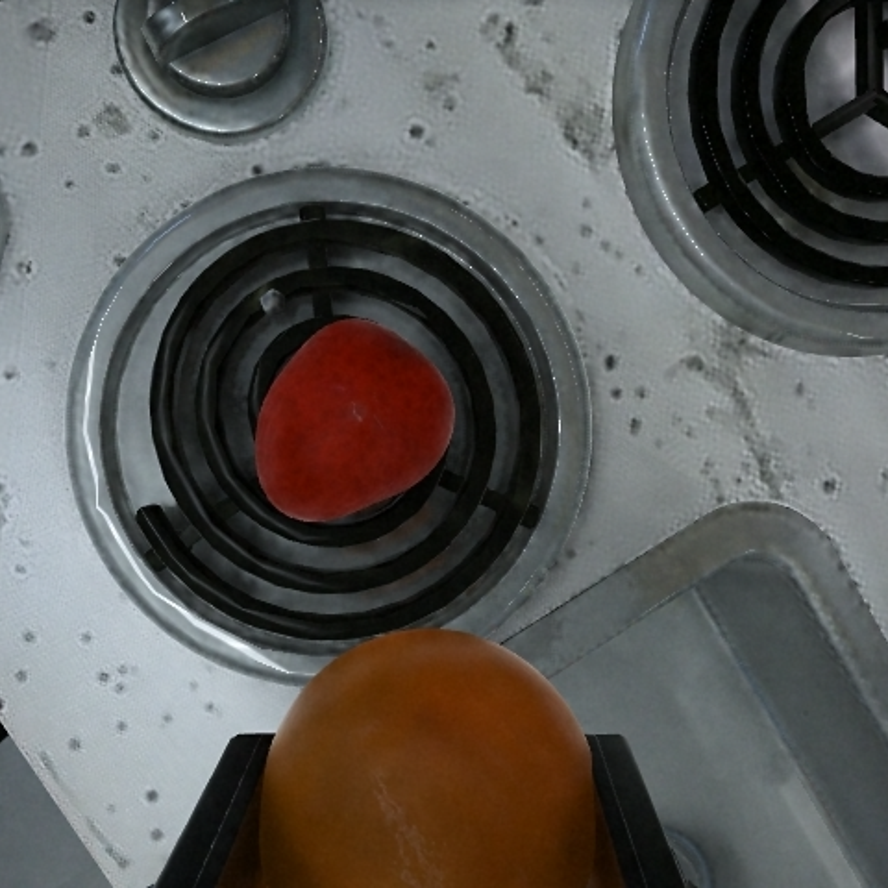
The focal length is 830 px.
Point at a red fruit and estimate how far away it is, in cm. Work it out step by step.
Pixel: (350, 383)
Edges: (272, 502), (421, 353)
Size in the image = √((421 - 272)² + (502 - 353)²) = 211 px
Real size ≈ 4.5 cm
Depth = focal length · real size / size in the image = 830 · 4.5 / 211 = 17.7 cm
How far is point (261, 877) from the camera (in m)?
0.098
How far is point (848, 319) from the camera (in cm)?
22.2
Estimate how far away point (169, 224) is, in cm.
20.5
